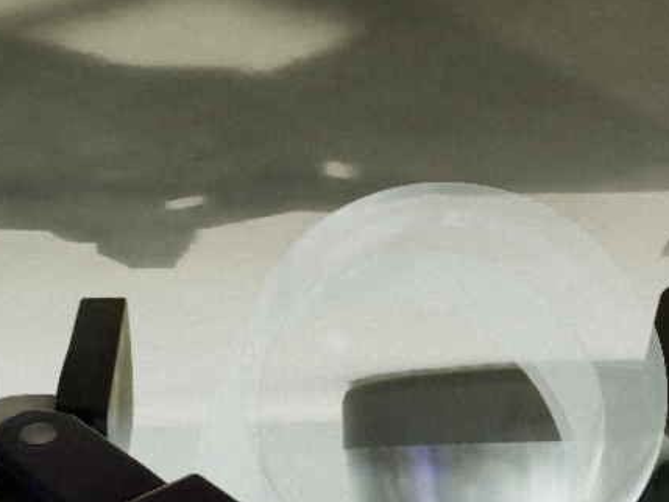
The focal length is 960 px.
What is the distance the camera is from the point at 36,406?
0.123 meters

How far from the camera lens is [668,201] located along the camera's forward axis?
141mm

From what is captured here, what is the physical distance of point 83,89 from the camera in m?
0.089

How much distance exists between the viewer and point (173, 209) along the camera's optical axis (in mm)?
131

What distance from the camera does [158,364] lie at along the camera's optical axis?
1.054 ft

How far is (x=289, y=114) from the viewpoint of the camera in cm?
9.8

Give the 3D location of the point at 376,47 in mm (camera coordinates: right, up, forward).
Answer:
(3, 17, 84)

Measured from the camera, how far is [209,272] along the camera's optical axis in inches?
6.82

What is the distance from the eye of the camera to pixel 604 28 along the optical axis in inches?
3.31

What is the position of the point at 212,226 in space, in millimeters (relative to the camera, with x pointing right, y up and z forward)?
(-18, 3, 141)

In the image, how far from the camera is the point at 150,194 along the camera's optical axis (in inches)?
4.83
